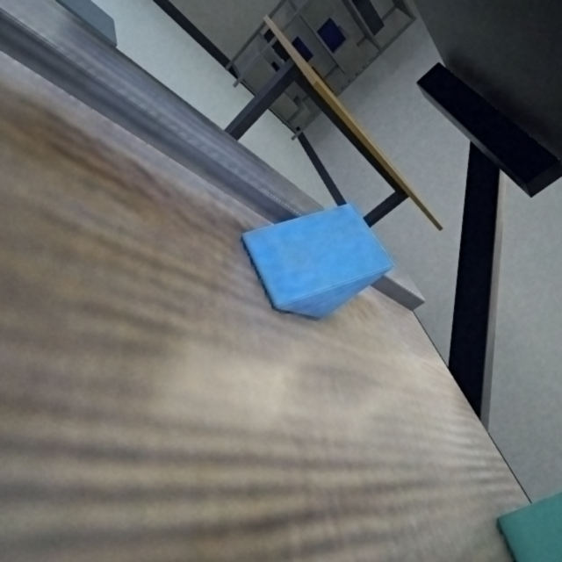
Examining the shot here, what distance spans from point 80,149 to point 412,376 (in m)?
0.153

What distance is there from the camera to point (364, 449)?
0.106 metres

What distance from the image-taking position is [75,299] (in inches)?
2.58

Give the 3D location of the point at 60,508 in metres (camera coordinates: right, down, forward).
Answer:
(-0.025, 0.026, 0.046)

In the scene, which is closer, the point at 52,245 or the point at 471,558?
the point at 52,245

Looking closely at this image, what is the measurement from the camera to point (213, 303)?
0.095 meters

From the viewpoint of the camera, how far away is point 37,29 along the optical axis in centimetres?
9.5

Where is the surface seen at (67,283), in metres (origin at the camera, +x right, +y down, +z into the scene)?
(-0.035, 0.000, 0.066)

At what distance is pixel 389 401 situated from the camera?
0.139 m

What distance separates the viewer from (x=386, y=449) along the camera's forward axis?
0.116 meters

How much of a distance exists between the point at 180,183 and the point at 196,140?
18mm

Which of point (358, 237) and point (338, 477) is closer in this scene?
point (338, 477)

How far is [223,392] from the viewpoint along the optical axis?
0.078 m

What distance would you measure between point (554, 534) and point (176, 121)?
0.596ft

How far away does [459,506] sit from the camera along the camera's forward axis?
13.0 centimetres

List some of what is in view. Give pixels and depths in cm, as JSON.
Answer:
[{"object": "blue triangle block", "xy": [325, 242], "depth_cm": 12.8}]

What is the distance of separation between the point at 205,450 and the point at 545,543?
133 mm

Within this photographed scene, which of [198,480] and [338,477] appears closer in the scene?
[198,480]
